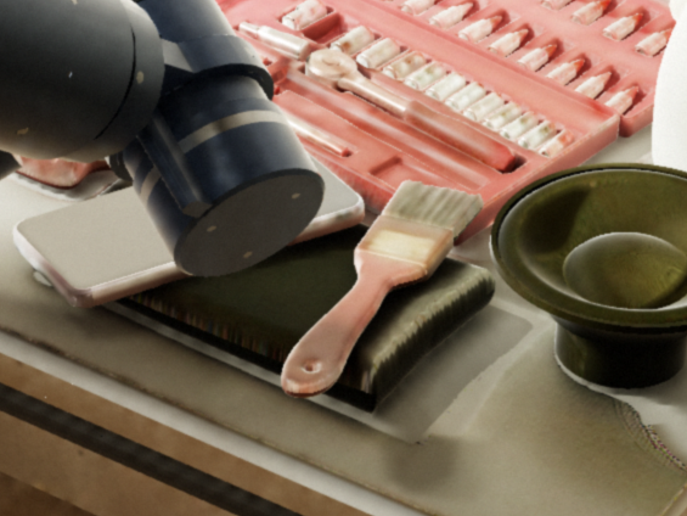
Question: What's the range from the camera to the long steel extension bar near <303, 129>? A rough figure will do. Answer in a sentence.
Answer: Judging by eye, the long steel extension bar near <303, 129> is 6 ft from the camera.

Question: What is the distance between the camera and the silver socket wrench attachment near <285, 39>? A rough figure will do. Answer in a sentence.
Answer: The silver socket wrench attachment near <285, 39> lies at roughly 6 ft from the camera.

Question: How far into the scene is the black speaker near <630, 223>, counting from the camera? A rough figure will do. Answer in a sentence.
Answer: Measured from the camera, the black speaker near <630, 223> is 6 ft away.

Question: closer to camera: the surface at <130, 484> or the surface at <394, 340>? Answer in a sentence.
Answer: In the depth comparison of the surface at <130, 484> and the surface at <394, 340>, the closer one is the surface at <394, 340>.

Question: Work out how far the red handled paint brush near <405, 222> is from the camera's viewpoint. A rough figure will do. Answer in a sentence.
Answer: The z-distance from the camera to the red handled paint brush near <405, 222> is 6 ft.

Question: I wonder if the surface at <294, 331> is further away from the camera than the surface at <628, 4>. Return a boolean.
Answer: False

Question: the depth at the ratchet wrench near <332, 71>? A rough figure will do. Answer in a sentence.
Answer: The depth of the ratchet wrench near <332, 71> is 6 ft.

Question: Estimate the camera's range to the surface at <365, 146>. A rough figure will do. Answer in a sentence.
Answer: The photo places the surface at <365, 146> at a depth of 6 ft.

